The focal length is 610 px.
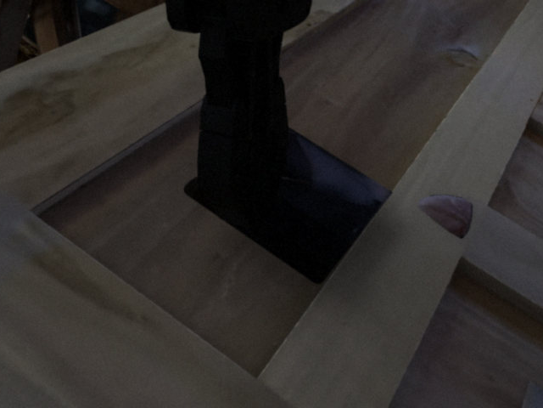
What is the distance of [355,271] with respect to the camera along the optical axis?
463 millimetres

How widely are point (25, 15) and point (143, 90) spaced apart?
47.6 centimetres

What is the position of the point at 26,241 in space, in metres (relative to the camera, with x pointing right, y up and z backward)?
(-0.159, -0.025, -0.392)

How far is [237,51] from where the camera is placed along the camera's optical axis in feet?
1.200

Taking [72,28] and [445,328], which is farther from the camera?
[72,28]

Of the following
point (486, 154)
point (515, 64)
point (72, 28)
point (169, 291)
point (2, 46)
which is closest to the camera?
point (169, 291)

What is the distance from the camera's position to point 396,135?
0.638 meters

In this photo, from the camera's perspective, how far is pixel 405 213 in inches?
20.85

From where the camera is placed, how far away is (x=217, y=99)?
1.202ft

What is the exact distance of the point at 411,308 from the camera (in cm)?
45.4

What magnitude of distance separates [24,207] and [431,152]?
0.386m

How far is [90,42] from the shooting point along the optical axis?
56.8cm

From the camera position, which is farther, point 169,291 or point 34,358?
point 169,291

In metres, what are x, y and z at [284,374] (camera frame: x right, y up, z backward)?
(0.008, -0.106, -0.382)

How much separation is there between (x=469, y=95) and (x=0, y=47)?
2.179ft

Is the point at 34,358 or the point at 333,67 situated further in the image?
the point at 333,67

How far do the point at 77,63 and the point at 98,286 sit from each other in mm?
244

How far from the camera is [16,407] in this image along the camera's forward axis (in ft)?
1.042

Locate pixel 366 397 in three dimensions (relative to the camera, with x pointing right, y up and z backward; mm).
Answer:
(60, -122, -388)

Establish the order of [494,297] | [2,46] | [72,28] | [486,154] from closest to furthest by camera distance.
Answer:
[494,297], [486,154], [2,46], [72,28]

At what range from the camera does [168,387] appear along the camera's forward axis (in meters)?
0.352

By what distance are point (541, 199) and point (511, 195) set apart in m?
0.037

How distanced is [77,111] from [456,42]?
56.2cm
